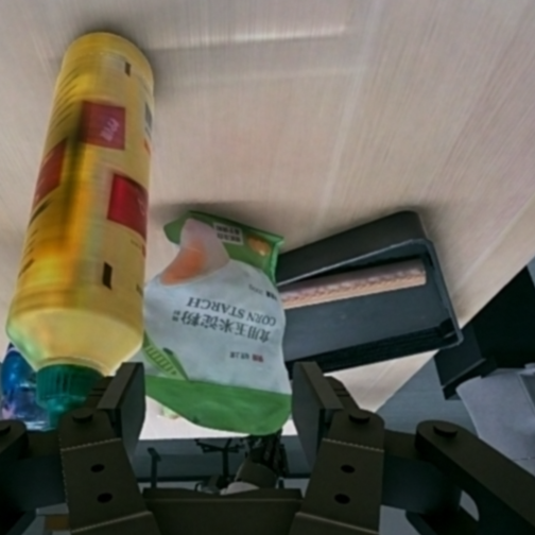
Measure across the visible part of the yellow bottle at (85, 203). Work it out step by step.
Actual size ~ 5.6 cm
Edge pixels: (32, 199), (148, 208)
Size in pixels = sqrt((148 - 32)**2 + (208 - 199)**2) = 116 px
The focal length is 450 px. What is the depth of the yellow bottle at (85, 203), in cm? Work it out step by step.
Depth = focal length * actual size / size in pixels = 450 * 5.6 / 116 = 21.7 cm
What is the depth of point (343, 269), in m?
0.492
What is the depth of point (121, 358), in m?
0.204
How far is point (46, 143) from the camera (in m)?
0.238
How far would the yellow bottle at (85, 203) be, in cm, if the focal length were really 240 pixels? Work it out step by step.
Depth = focal length * actual size / size in pixels = 240 * 5.6 / 116 = 11.6 cm
